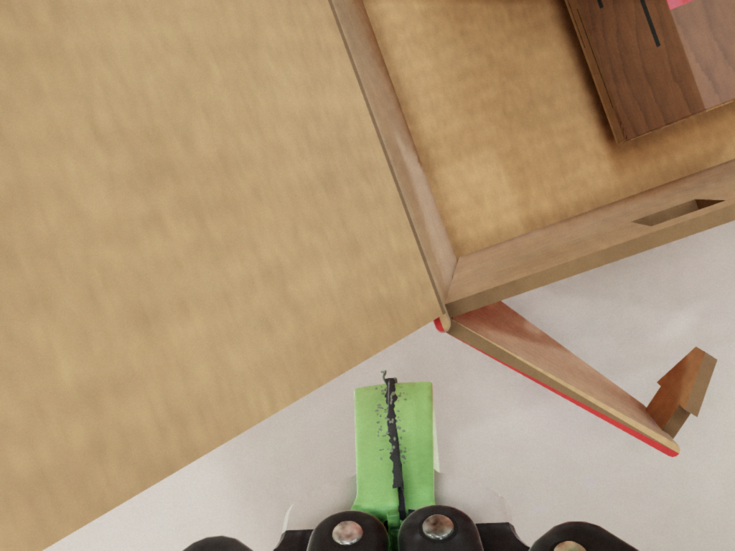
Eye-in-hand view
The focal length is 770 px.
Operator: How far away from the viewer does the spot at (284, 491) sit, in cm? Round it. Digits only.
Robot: 24
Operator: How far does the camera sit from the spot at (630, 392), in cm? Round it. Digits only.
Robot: 22
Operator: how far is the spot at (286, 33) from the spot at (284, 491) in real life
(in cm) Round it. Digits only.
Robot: 17
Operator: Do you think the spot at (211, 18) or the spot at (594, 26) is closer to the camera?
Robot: spot at (211, 18)
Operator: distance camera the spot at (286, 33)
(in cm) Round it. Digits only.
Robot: 11
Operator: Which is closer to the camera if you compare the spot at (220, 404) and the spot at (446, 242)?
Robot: spot at (220, 404)
